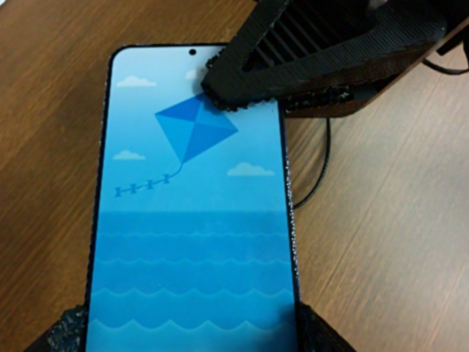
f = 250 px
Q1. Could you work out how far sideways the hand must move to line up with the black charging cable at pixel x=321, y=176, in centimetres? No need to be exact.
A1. right 13 cm

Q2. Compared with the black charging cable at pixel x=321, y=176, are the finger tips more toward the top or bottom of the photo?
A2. bottom

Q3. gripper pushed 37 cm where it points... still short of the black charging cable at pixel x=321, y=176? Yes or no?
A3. no

